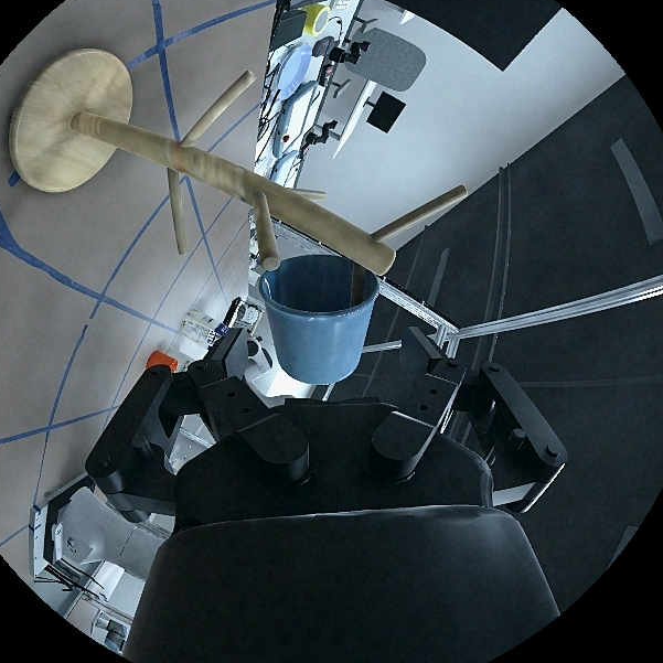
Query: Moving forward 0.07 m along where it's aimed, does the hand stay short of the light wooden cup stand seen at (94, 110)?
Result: no
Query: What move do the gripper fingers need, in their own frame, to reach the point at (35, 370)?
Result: Measured from the fingertips in the gripper frame, the point at (35, 370) lies 0.356 m left, 0.077 m down and 0.033 m forward.
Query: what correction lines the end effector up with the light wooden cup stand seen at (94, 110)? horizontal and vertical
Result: Lining up the fingers on the light wooden cup stand seen at (94, 110) means moving them 0.199 m left and 0.184 m up.
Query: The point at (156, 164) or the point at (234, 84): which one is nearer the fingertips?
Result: From the fingertips, the nearer of the point at (156, 164) and the point at (234, 84) is the point at (234, 84).
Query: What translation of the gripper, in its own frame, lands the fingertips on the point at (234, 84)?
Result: The hand-frame displacement from the fingertips to the point at (234, 84) is 0.050 m left, 0.146 m up and 0.007 m forward.
